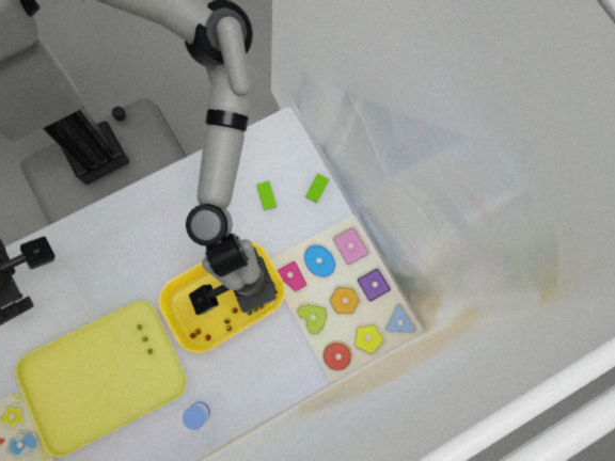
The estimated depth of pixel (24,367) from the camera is 1.093 metres.
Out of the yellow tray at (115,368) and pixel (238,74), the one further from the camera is the yellow tray at (115,368).
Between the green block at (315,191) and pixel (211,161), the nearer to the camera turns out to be pixel (211,161).
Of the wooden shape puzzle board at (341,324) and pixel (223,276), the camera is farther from the wooden shape puzzle board at (341,324).
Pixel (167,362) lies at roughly 1.117 metres from the camera.
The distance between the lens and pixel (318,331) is 1.147 metres.
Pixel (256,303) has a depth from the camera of 0.973 metres.
